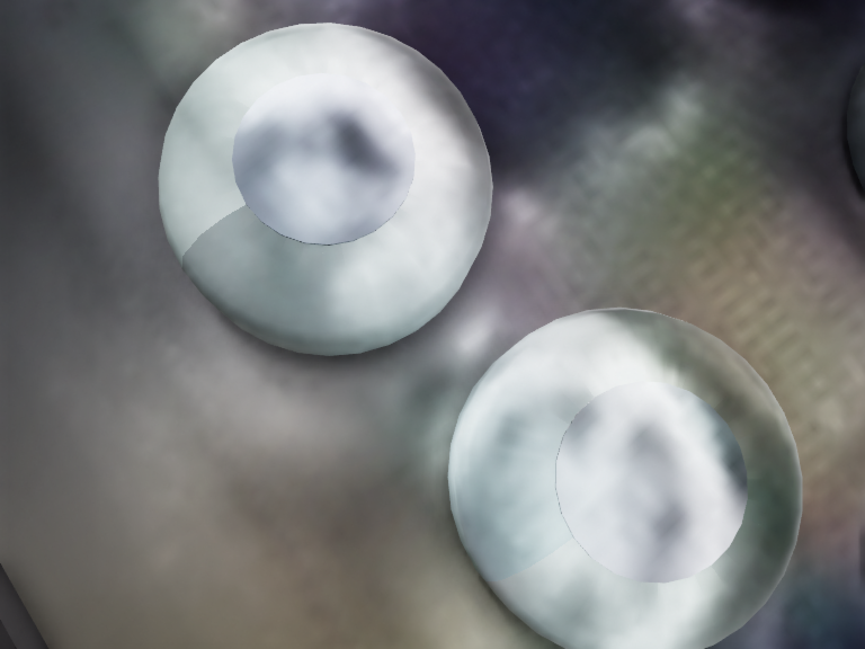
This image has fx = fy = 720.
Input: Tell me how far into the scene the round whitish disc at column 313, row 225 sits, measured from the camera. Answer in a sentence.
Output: The camera is separated from the round whitish disc at column 313, row 225 by 132 millimetres.
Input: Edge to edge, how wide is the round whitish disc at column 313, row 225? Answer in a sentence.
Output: To fit around the round whitish disc at column 313, row 225, the fingers should spread 65 millimetres.
